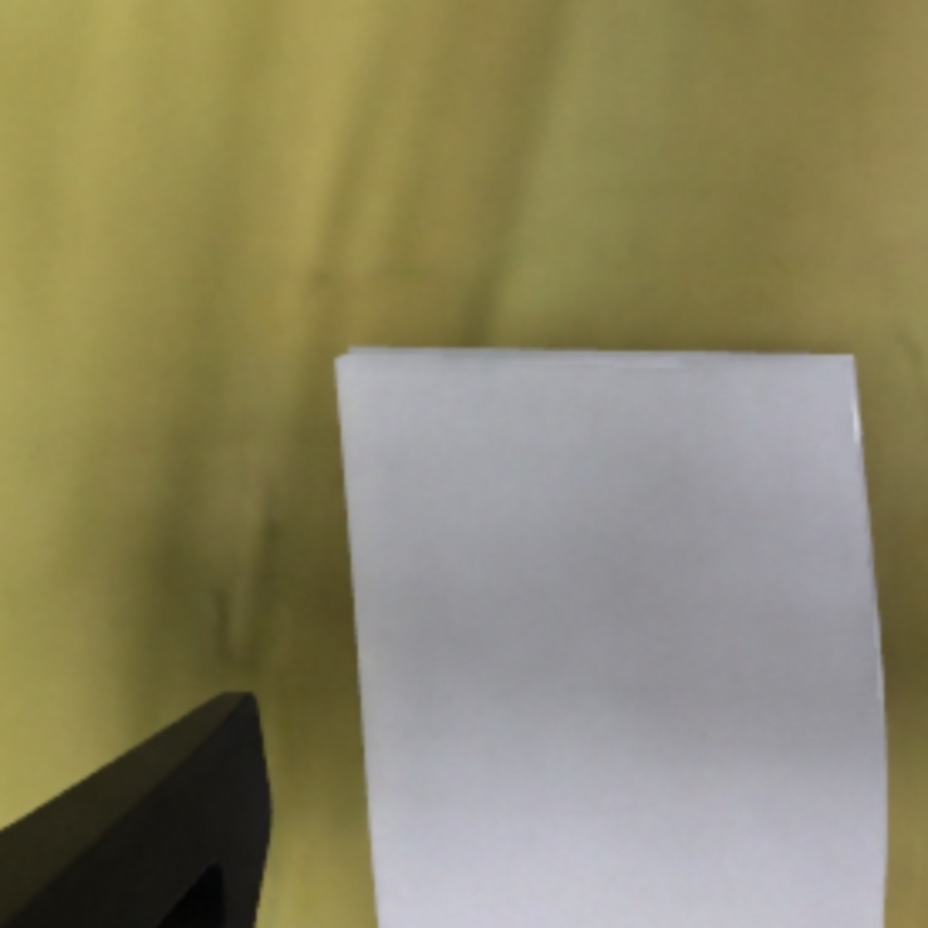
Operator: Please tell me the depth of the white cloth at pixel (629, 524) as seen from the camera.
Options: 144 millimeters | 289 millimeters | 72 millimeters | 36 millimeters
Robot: 144 millimeters
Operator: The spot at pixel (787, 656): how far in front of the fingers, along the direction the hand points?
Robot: 21 millimeters
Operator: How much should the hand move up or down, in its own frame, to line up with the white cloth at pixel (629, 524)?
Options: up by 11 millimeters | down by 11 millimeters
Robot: up by 11 millimeters
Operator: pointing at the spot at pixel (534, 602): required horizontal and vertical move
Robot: left by 12 millimeters and up by 2 millimeters
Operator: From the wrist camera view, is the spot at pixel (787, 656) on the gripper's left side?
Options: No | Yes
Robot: No
